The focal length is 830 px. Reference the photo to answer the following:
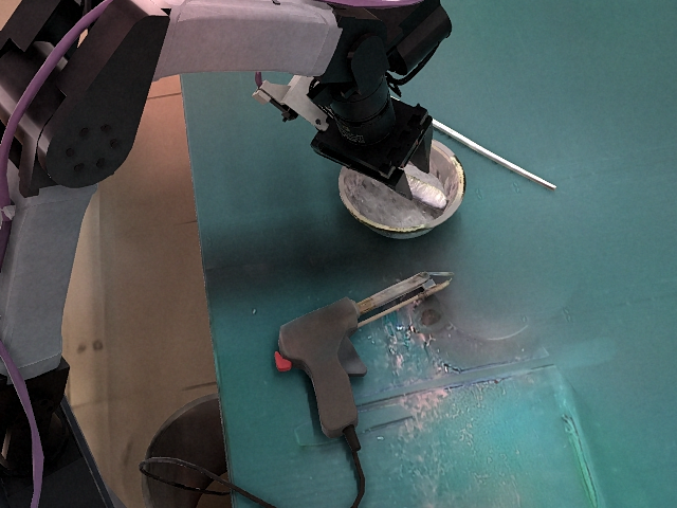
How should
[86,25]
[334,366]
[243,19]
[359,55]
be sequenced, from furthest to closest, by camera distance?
[334,366] > [359,55] > [243,19] > [86,25]

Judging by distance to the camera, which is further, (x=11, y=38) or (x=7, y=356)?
(x=7, y=356)

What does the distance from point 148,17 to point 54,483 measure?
1.491ft

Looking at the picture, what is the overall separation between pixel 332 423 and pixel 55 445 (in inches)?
9.89

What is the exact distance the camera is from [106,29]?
491mm

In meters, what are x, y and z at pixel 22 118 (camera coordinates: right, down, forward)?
(-0.194, -0.084, 0.511)

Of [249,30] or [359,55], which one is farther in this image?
[359,55]

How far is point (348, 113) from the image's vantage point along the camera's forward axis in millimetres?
757

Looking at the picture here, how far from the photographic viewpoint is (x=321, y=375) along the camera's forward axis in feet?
2.602

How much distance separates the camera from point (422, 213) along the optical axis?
36.00 inches

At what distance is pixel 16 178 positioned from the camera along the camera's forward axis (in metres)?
0.543

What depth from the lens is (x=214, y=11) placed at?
0.552 meters

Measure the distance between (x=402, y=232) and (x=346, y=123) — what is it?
14.5 centimetres

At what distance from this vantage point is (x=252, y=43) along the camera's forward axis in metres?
0.592

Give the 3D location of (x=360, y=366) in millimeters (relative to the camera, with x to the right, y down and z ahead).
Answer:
(21, 109, 805)

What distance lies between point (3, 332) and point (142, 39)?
260 millimetres

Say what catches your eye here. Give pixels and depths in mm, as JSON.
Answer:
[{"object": "round whitish-grey container", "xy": [456, 189], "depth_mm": 900}, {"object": "black power cord", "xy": [168, 459], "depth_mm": 826}, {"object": "grey soldering gun", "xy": [334, 358], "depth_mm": 802}, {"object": "long white stick", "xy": [451, 133], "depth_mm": 980}]

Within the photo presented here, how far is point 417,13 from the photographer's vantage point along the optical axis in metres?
0.724
